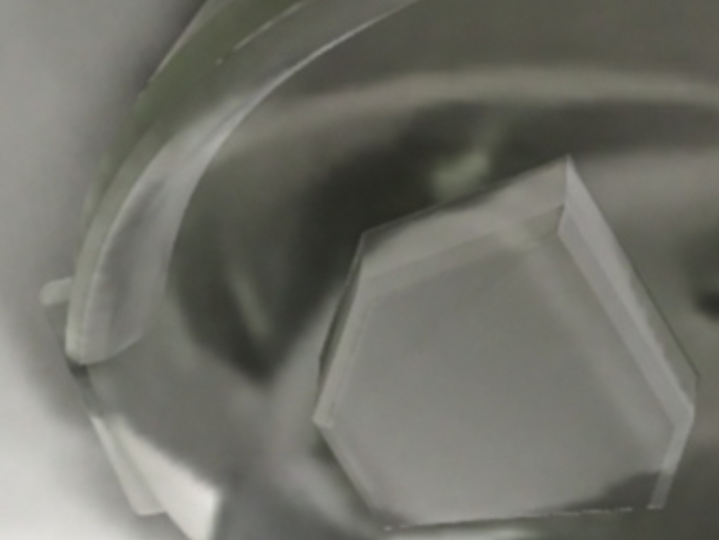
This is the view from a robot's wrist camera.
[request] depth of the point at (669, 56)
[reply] 0.168 metres
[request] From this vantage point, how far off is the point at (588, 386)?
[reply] 0.175 metres
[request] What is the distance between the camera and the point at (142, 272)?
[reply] 0.175 metres
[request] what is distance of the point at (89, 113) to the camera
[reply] 0.190 metres
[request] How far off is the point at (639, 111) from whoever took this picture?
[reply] 0.171 metres
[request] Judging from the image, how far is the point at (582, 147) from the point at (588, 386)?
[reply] 0.019 metres
